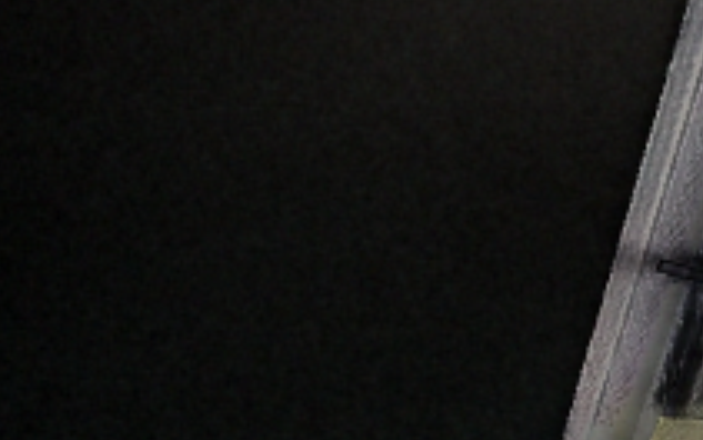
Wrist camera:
1. depth of the spot at pixel column 58, row 88
Round it.
Roughly 17cm.
2. From this vantage point, how far off is the spot at pixel column 661, row 345? Round it.
Maybe 22cm.
3. The spot at pixel column 661, row 345 from the spot at pixel column 684, row 268, distance? Round it.
Around 2cm, point to point.
4. Estimate the true distance between the spot at pixel column 294, row 338 and the spot at pixel column 361, row 101. Round it.
It comes to 4cm.
5. Checking: how far is the spot at pixel column 294, row 338 from my camera right now? Round it.
Depth: 19cm.
